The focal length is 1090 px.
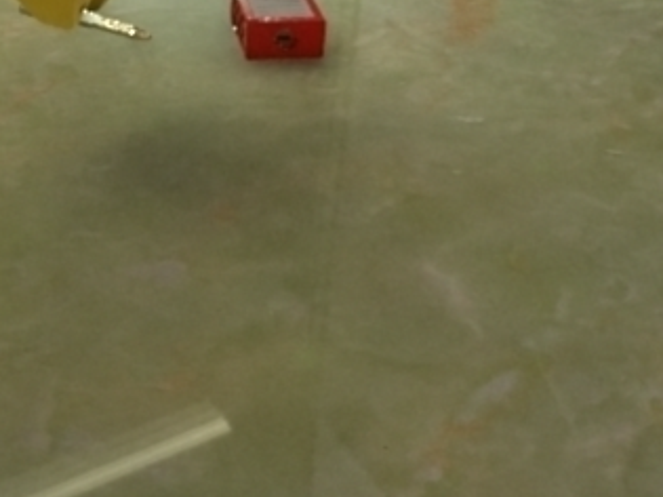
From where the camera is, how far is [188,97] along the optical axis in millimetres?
470

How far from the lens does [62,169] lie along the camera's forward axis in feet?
1.36

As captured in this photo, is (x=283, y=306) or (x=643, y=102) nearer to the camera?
(x=283, y=306)

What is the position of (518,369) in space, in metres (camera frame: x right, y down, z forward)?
(0.058, 0.038, 0.347)

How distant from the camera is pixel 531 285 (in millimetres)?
383

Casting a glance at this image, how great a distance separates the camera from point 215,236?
15.29 inches

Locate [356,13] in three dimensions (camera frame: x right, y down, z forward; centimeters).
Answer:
(1.3, -12.2, 55.9)

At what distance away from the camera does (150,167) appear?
42.2 cm

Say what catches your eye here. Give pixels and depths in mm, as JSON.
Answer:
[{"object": "red padlock", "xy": [287, 34], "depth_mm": 503}]

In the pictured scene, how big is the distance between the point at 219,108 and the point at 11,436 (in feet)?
0.67

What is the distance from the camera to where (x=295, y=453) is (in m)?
0.31

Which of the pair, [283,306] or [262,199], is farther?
[262,199]

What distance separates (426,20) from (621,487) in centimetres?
31.2

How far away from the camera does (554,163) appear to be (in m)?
0.45

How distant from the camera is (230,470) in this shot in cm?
30.1

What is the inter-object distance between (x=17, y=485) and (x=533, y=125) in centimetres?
28.1

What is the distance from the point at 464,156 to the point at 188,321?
0.15m
